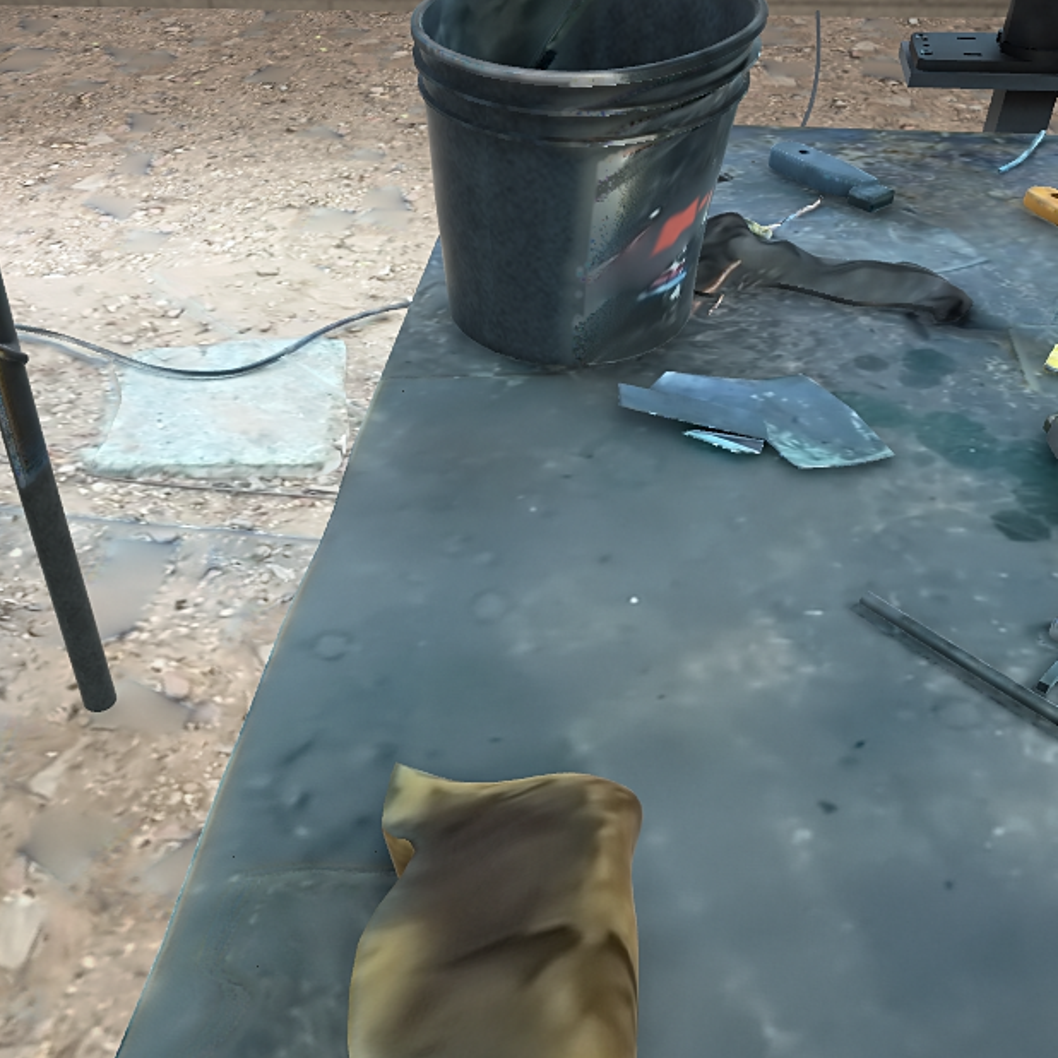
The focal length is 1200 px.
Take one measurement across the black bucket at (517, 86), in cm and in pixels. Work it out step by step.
True size ≈ 16.1 cm
Edge pixels: (431, 166), (720, 166)
Size in the image = 720 - 431 = 289 px
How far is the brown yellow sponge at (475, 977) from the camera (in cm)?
36.9
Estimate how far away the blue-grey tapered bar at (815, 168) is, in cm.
92.9
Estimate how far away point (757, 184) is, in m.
0.898
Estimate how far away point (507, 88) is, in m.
0.610
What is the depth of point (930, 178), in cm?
89.0
